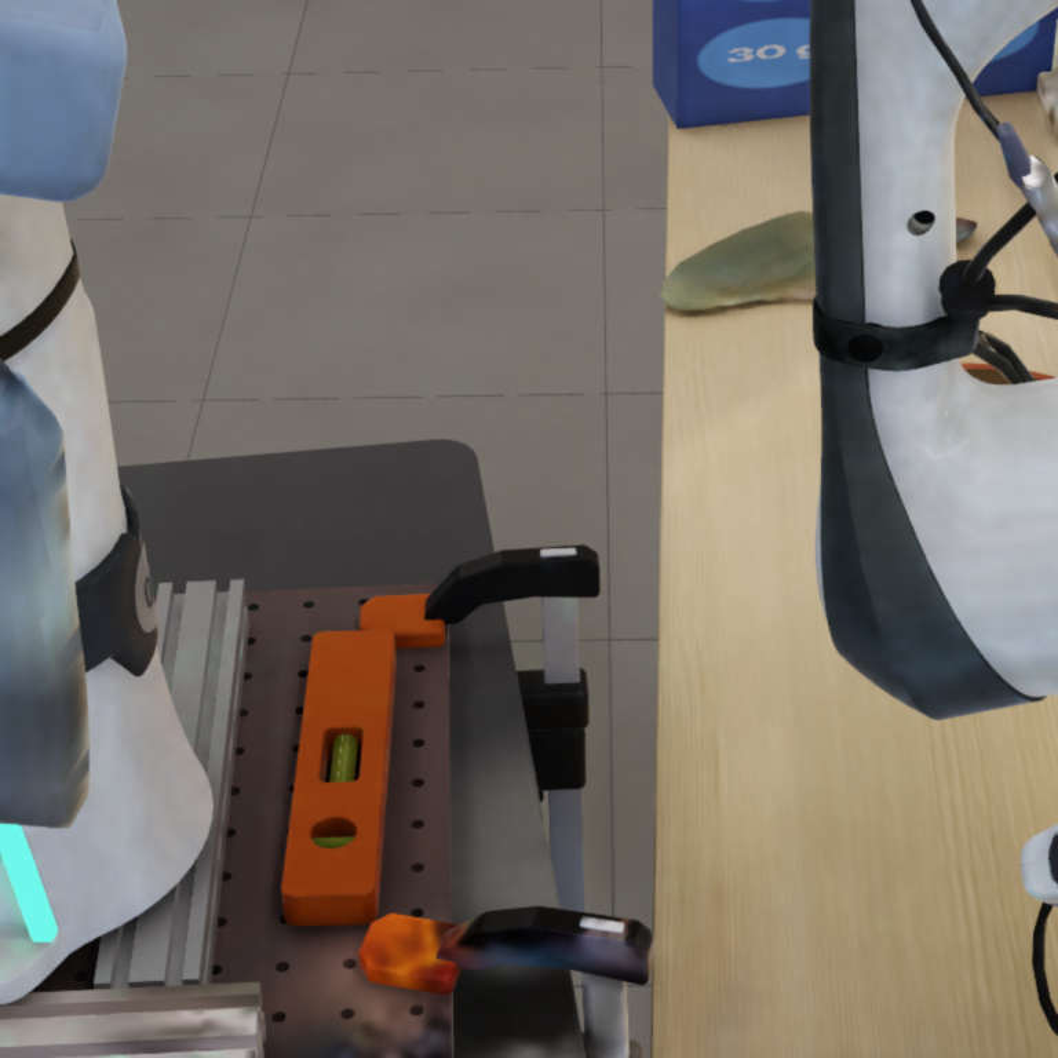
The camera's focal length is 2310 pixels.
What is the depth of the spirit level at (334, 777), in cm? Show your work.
True span ≈ 3.8 cm
Edge pixels: (294, 774), (388, 781)
Apparent span = √((388 - 294)² + (781 - 774)²) = 94 px
Depth = focal length · true span / apparent span = 2310 · 3.8 / 94 = 93.4 cm
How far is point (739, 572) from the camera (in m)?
1.30
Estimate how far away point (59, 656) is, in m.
0.47
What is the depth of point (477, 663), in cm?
104.3
